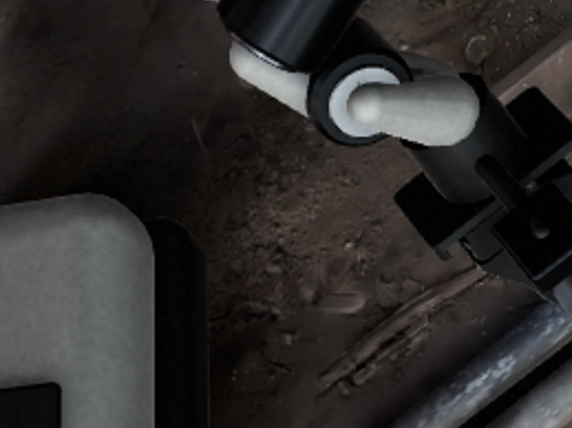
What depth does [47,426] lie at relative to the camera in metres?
1.463

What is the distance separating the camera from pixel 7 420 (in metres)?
1.474

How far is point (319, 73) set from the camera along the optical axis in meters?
1.253

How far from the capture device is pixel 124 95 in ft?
5.844

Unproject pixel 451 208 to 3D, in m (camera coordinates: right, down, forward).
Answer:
(0.091, -0.003, 1.327)

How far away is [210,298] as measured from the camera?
1707 millimetres

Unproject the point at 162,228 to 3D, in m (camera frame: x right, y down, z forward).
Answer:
(-0.082, 0.010, 1.596)

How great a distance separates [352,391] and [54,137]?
0.315 metres

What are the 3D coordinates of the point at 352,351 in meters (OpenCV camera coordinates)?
(0.045, 0.094, 1.649)

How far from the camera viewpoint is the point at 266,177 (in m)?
1.727

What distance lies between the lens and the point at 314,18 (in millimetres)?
1225

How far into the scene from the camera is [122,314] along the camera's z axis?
1.502 meters

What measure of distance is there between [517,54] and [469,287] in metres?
0.173

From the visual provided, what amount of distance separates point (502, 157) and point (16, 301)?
361 mm

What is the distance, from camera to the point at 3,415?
58.11 inches
